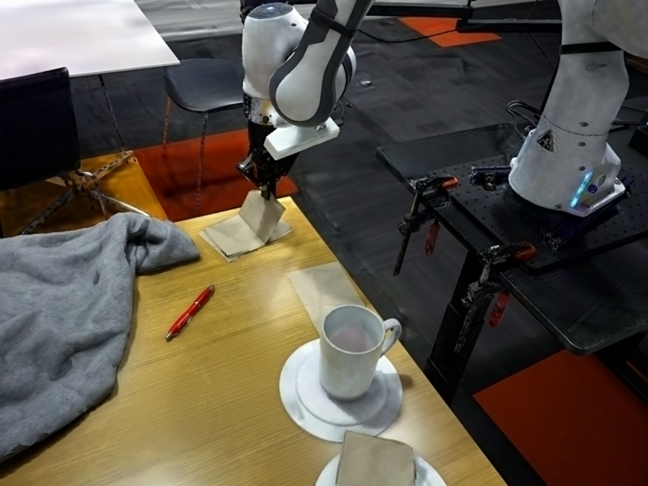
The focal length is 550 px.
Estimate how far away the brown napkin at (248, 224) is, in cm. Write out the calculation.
Real size ≈ 14.4 cm
Edges: (220, 248), (278, 200)
Size in the image = √((278 - 220)² + (248 - 200)²) = 75 px
Depth = focal length × real size / size in the image = 550 × 14.4 / 75 = 105.6 cm
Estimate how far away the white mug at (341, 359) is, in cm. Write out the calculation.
Real size ≈ 14.0 cm
Edges: (323, 390), (371, 310)
Size in the image = √((371 - 323)² + (390 - 310)²) = 93 px
Depth = focal length × real size / size in the image = 550 × 14.0 / 93 = 82.8 cm
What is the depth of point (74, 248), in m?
0.966
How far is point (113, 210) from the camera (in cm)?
231.6
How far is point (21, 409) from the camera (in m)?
0.741
